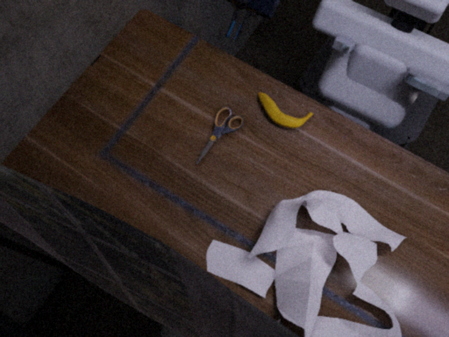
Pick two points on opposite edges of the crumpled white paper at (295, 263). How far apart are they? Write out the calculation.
Physical size: about 41.6 cm
Opposite edges: (206, 263), (375, 263)
Apparent size = 375 - 206 = 169 px
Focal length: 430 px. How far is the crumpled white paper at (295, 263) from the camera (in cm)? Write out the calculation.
Depth = focal length * physical size / apparent size = 430 * 41.6 / 169 = 105.8 cm
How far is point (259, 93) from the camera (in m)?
1.28
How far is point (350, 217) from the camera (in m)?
1.15
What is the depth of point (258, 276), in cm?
110.3
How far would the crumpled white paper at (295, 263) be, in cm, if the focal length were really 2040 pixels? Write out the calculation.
Depth = focal length * physical size / apparent size = 2040 * 41.6 / 169 = 502.2 cm
